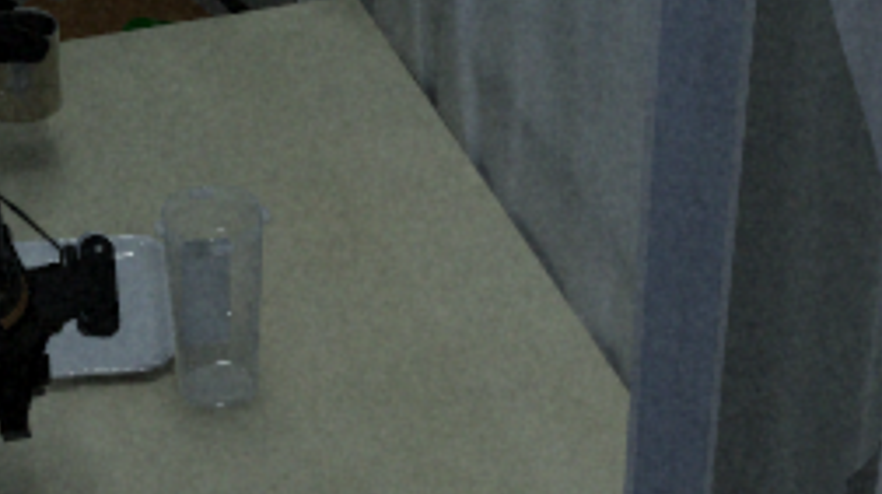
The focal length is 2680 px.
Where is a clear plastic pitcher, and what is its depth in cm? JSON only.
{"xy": [204, 306], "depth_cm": 209.2}
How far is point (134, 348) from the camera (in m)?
2.212
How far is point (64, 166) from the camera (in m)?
2.448
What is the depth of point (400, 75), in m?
2.605
